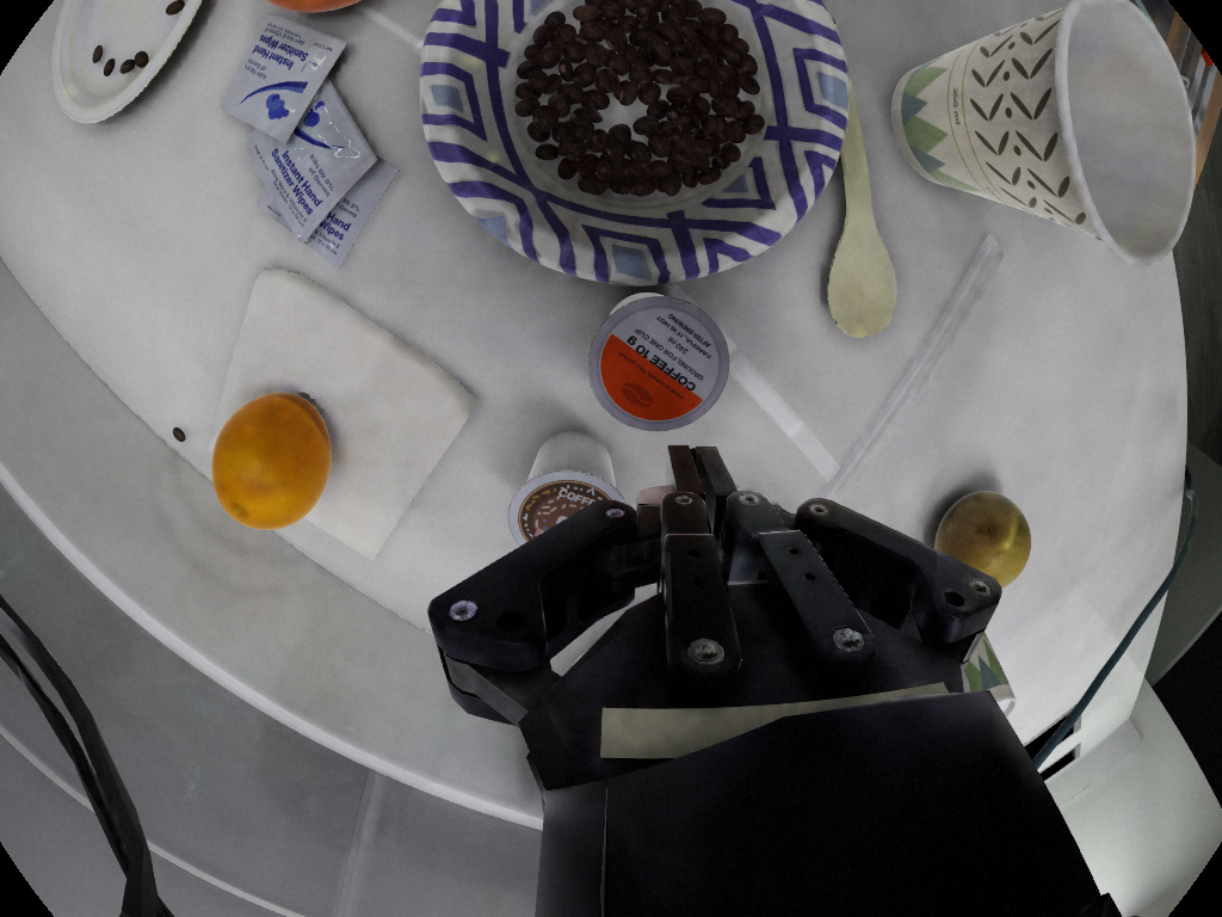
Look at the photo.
open gripper how much for the coffee pod at 636,370?
A. 0.088 m
B. 0.272 m
C. 0.050 m
D. 0.155 m
Answer: C. 0.050 m
which is deeper the wrapped straw or the orange fruit
A. the wrapped straw
B. the orange fruit
Answer: A. the wrapped straw
